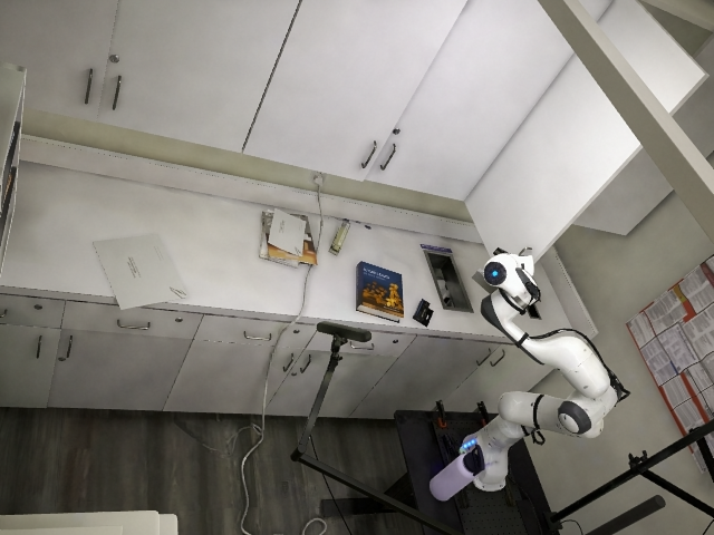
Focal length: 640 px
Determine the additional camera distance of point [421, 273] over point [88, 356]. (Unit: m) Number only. 0.52
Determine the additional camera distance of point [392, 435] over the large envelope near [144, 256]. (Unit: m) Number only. 1.04
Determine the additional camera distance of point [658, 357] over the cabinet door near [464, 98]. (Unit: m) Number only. 0.55
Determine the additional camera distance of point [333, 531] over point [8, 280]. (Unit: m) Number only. 0.85
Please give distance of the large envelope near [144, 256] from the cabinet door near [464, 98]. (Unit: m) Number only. 1.24
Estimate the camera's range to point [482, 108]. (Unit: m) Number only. 2.15
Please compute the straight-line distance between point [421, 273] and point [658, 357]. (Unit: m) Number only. 1.05
